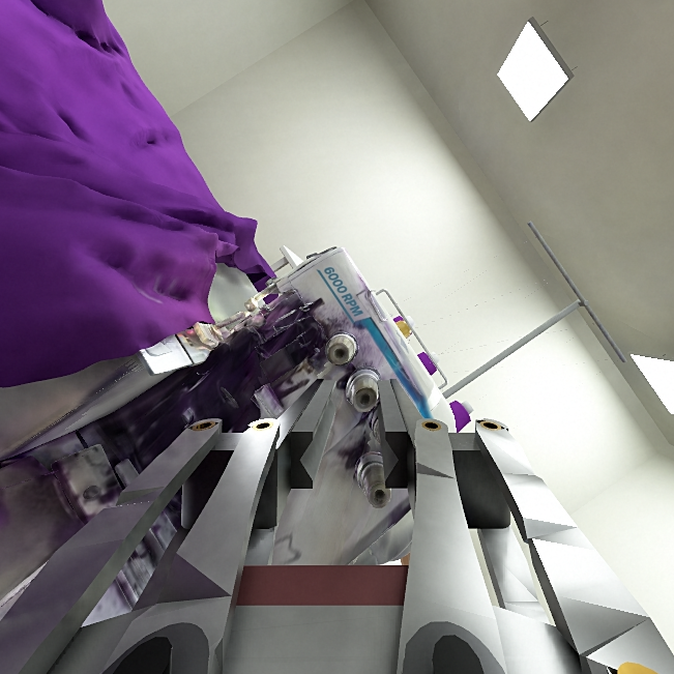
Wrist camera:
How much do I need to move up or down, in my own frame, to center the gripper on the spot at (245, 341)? Up: 0.028 m.
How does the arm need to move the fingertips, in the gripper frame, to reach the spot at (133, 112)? Left: 0.277 m / up: 0.293 m / forward: 0.132 m.
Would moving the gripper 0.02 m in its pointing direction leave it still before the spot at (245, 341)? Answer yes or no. Yes.
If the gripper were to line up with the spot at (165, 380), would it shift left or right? Left.
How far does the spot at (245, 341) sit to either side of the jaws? Left: 0.088 m.
